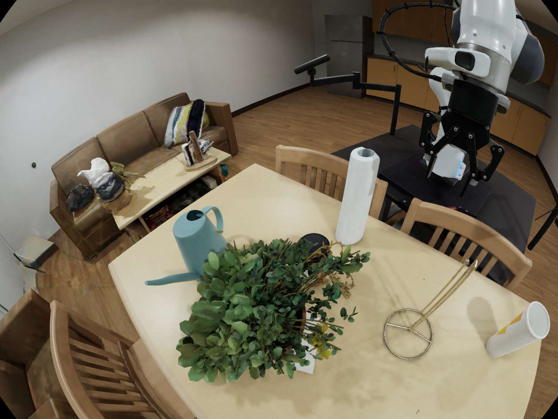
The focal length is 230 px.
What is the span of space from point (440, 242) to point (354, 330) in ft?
3.75

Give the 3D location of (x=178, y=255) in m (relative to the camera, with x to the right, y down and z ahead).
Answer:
(-0.320, 0.145, 0.677)

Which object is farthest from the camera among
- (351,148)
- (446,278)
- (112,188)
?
(112,188)

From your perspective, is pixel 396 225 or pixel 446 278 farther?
pixel 396 225

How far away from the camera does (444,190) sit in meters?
0.79

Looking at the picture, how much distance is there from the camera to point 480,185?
2.603ft

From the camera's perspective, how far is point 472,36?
16.1cm

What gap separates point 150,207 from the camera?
4.762 feet

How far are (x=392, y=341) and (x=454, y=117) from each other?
0.47 m

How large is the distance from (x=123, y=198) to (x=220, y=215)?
1.25m

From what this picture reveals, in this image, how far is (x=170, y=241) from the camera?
0.72m

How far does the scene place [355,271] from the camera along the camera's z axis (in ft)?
1.05

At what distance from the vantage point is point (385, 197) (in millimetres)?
1401

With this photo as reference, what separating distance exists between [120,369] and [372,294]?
0.84 m

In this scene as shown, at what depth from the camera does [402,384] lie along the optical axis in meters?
0.35

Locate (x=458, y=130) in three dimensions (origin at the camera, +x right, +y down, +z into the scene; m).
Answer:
(0.259, -0.114, 0.249)

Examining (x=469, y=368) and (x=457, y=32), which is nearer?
(x=457, y=32)

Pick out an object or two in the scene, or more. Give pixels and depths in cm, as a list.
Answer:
- white paper towel roll (359,176): 49.1 cm
- paper towel holder (474,265): 25.2 cm
- potted green plant (263,308): 32.5 cm
- white cup (511,331): 27.0 cm
